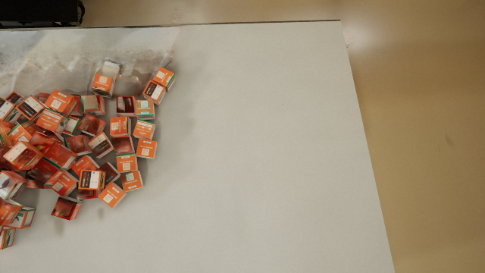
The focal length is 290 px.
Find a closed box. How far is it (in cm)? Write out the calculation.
Pixel: (123, 147)
Opposite edges: (113, 146), (132, 143)
Span in pixels = √((132 - 113)² + (146 - 143)²) = 19 px
Real span ≈ 5.2 cm
Depth = focal length · real span / span in pixels = 290 · 5.2 / 19 = 79.4 cm
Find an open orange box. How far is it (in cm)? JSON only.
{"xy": [107, 78], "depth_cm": 84.3}
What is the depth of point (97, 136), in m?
0.81
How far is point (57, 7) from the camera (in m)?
1.41
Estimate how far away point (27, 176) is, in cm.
76.2
